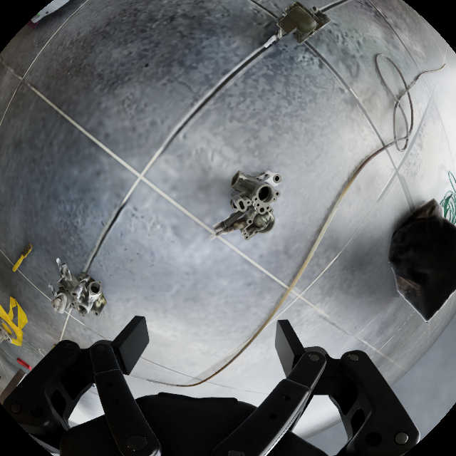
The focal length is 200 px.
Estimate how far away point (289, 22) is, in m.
0.182
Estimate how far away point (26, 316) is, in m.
0.349
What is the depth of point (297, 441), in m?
0.031
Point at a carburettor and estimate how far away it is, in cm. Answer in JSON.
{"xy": [258, 221], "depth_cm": 32.5}
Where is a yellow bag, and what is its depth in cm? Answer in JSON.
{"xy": [22, 315], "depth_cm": 34.6}
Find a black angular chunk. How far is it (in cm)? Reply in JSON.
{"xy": [420, 235], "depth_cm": 33.1}
